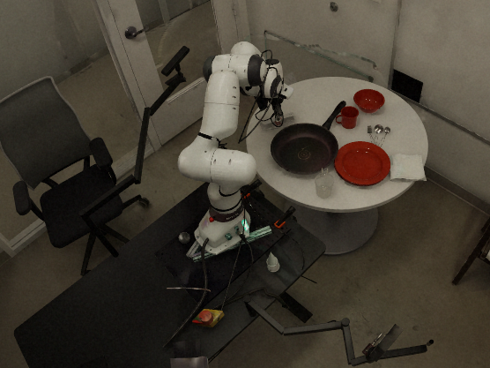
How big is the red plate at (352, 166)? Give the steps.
Physical size ≈ 25.9 cm
Edge pixels: (334, 163), (390, 163)
Size in pixels = 390 - 334 = 56 px
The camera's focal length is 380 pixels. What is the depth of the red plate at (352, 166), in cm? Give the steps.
Distance = focal length · physical size / size in pixels = 380 · 25.9 / 56 = 175.8 cm
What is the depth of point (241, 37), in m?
3.020
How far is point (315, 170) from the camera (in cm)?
163.5
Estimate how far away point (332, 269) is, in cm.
212.1
